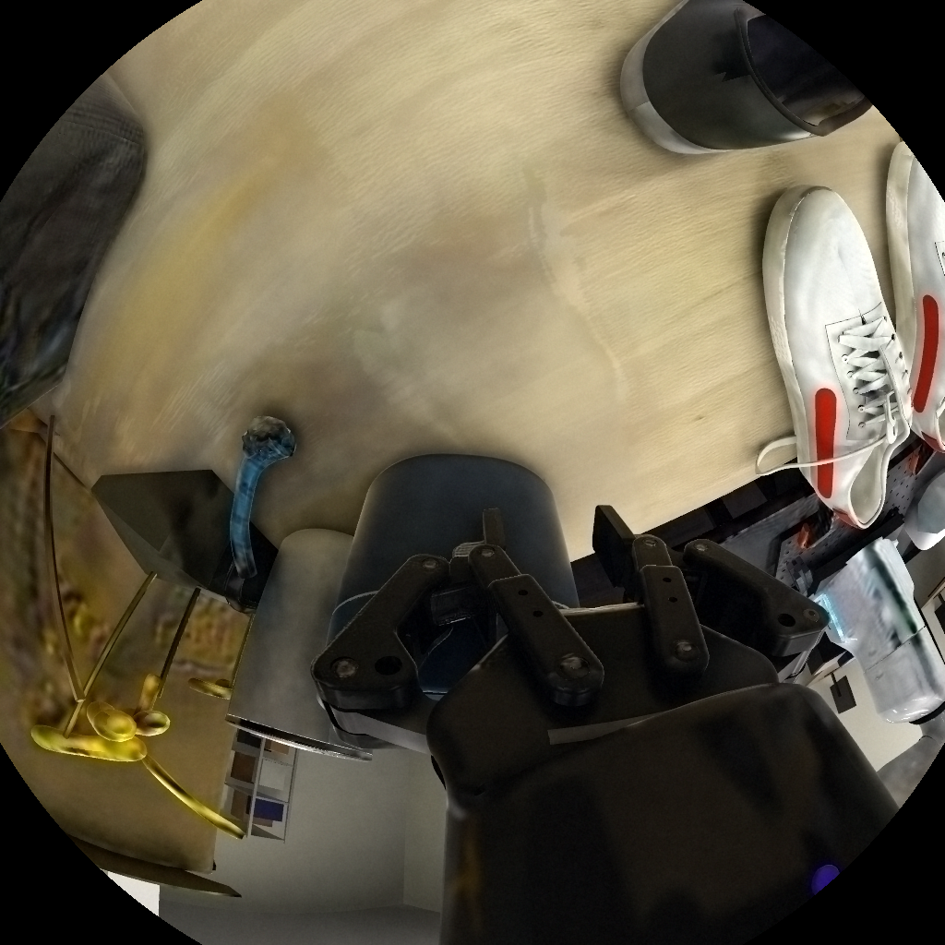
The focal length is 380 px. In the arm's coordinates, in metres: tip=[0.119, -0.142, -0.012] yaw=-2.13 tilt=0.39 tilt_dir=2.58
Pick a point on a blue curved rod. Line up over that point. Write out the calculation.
Blue curved rod: pixel (265, 442)
Spot straight below the gripper: (529, 438)
Gap right in the image ≈ -0.151 m
Gap up in the image ≈ 0.019 m
Image right, in the arm's axes = (cos(yaw), sin(yaw)) = (cos(-2.13), sin(-2.13)) = (-0.531, -0.848)
Image up, in the arm's axes = (-sin(yaw), cos(yaw)) = (0.848, -0.531)
Move = gap right × image right + gap up × image up = -0.151 × (-0.531, -0.848) + 0.019 × (0.848, -0.531) = (0.096, 0.118) m
Target = tip + move = (0.119, -0.142) + (0.096, 0.118) = (0.215, -0.024) m
Length of the move = √(0.096² + 0.118²) = 0.152 m
Already lined up (within 0.02 m)? 0.152 ≥ 0.02, so no
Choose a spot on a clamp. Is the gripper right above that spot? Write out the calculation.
Clamp: pixel (823, 525)
Spot straight below the gripper: (529, 438)
Gap right in the image ≈ 0.332 m
Gap up in the image ≈ -0.098 m
Image right, in the arm's axes = (cos(yaw), sin(yaw)) = (cos(-2.13), sin(-2.13)) = (-0.531, -0.848)
Image up, in the arm's axes = (-sin(yaw), cos(yaw)) = (0.848, -0.531)
Move = gap right × image right + gap up × image up = 0.332 × (-0.531, -0.848) + (-0.098) × (0.848, -0.531) = (-0.259, -0.229) m
Target = tip + move = (0.119, -0.142) + (-0.259, -0.229) = (-0.140, -0.371) m
Length of the move = √((-0.259)² + (-0.229)²) = 0.346 m
Lined up (within 0.02 m)? 0.346 ≥ 0.02, so no
